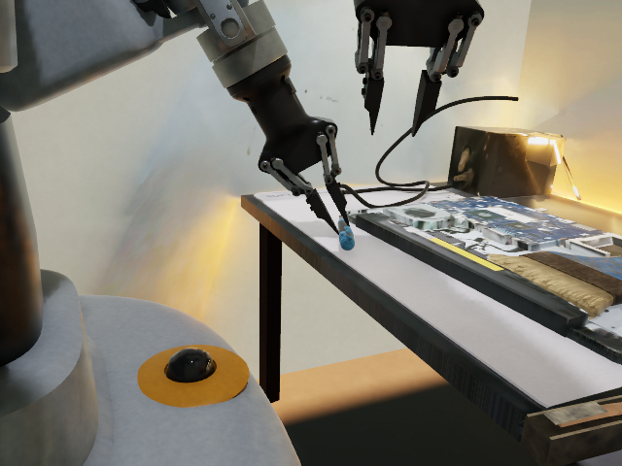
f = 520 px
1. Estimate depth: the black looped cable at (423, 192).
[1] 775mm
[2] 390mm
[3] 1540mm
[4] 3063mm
[1]
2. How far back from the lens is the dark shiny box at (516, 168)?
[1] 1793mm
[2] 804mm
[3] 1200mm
[2]
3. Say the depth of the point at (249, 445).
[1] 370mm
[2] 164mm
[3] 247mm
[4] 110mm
[1]
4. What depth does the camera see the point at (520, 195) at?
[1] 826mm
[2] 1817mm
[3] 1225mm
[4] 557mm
[1]
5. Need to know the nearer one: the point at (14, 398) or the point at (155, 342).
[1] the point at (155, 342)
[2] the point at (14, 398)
[2]
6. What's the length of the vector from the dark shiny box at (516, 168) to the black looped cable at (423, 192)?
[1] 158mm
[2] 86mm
[1]
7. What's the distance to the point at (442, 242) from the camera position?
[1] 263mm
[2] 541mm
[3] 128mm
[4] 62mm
[2]
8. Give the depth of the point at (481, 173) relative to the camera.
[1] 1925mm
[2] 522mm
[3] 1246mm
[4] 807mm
[4]
